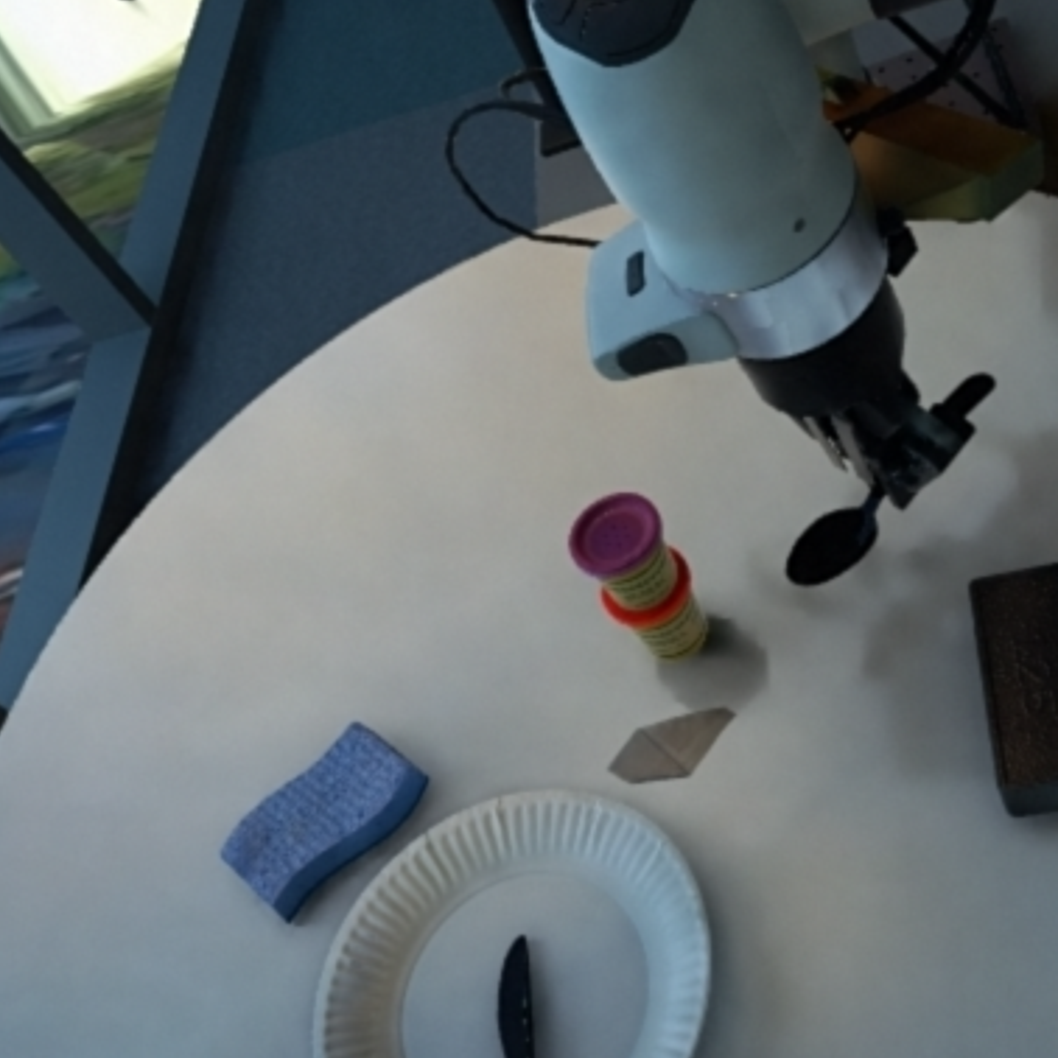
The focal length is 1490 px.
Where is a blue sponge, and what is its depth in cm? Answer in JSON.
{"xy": [370, 771], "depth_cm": 86.5}
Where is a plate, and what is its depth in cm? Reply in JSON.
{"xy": [401, 989], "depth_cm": 80.3}
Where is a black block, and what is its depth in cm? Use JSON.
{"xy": [1020, 701], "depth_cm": 72.7}
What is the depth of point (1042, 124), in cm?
125.1
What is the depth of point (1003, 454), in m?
0.842
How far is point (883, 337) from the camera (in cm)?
64.6
